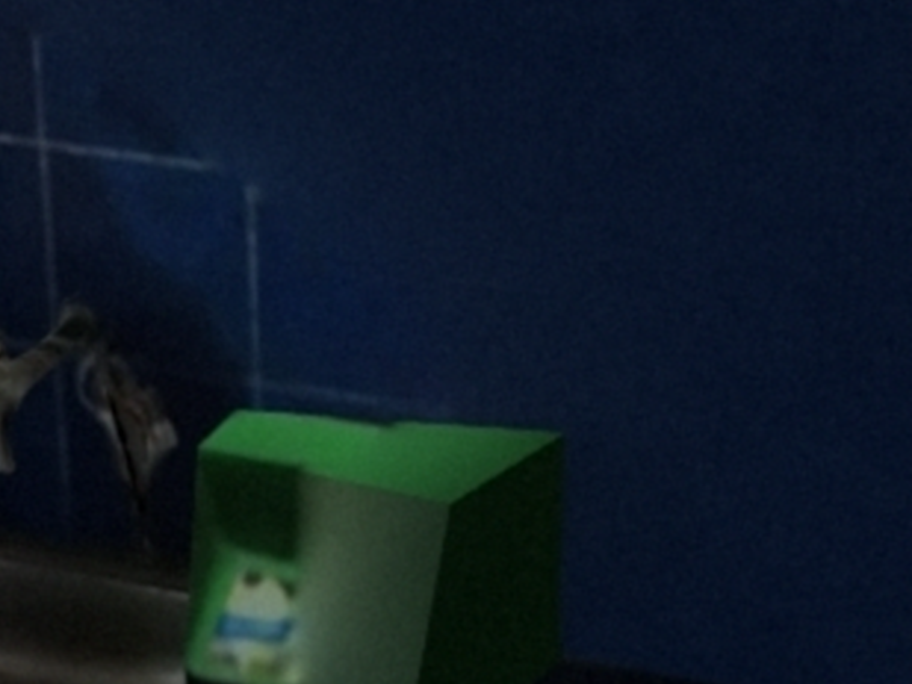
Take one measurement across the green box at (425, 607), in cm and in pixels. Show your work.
True size ≈ 33.3 cm
Opposite edges: (189, 592), (560, 617)
Size in the image = sqrt((560 - 189)^2 + (617 - 592)^2) = 372 px
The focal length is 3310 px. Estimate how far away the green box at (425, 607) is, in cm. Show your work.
Depth = focal length * true size / size in the image = 3310 * 33.3 / 372 = 296.3 cm
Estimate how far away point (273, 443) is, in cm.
280.8
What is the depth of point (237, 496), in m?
2.794
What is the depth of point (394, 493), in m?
2.734
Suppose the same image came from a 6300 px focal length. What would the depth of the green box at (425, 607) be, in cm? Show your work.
Depth = focal length * true size / size in the image = 6300 * 33.3 / 372 = 564.0 cm
